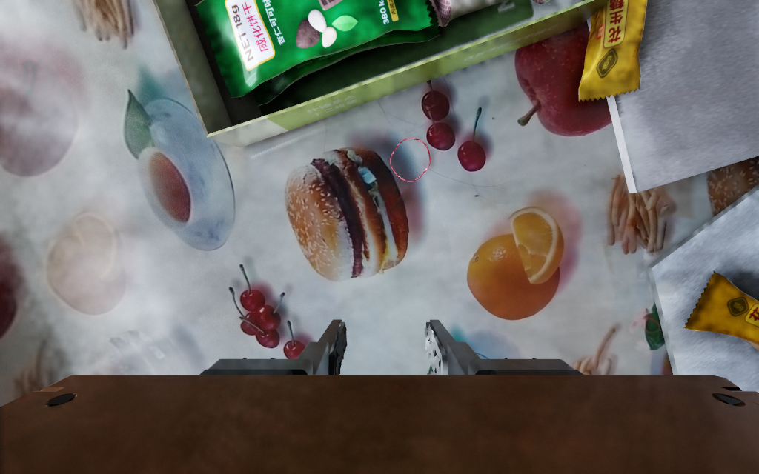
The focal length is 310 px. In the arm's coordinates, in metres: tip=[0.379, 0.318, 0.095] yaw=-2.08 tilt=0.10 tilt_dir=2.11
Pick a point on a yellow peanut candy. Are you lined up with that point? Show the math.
Yellow peanut candy: pixel (715, 310)
Spot straight below the gripper: (388, 286)
Gap right in the picture: about 0.221 m
Gap up in the picture: about -0.007 m
Picture right, in the arm's axes = (cos(yaw), sin(yaw)) = (cos(-2.08), sin(-2.08)) = (-0.487, -0.873)
Picture up, in the arm's axes = (-sin(yaw), cos(yaw)) = (0.873, -0.487)
Move = gap right * picture right + gap up * picture up = 0.221 * (-0.487, -0.873) + (-0.007) * (0.873, -0.487) = (-0.114, -0.190) m
Goal = tip + move = (0.379, 0.318) + (-0.114, -0.190) = (0.265, 0.128) m
Distance to move = sqrt((-0.114)^2 + (-0.190)^2) = 0.222 m
Lined up (within 0.02 m)? 0.222 >= 0.02, so no
